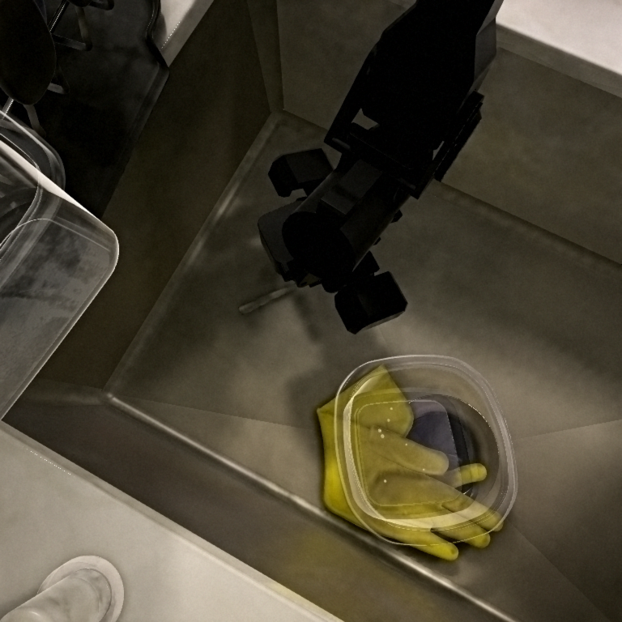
Pixel <146, 16> is at a depth of 35.1 cm.
In this image, the depth of the clear plastic container at <389, 449> is roughly 49.6 cm.
By my estimate, pixel <162, 230> is 47.6 cm from the camera.
